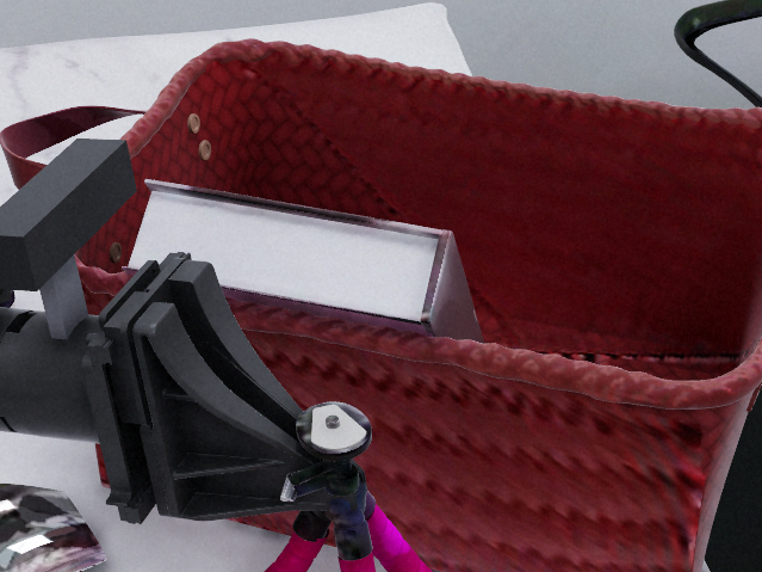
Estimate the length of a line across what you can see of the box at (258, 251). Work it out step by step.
Physical size ≈ 16.5 cm
Endpoints: (139, 231), (468, 288)
Size in pixels = √((468 - 139)² + (288 - 231)²) = 334 px
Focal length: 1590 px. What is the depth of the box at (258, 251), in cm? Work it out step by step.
Depth = focal length × physical size / size in pixels = 1590 × 16.5 / 334 = 78.5 cm
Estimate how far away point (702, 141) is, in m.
0.91
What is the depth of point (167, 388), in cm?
67.2
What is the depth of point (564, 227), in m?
0.97
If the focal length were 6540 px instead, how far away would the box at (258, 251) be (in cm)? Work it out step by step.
Depth = focal length × physical size / size in pixels = 6540 × 16.5 / 334 = 323.1 cm
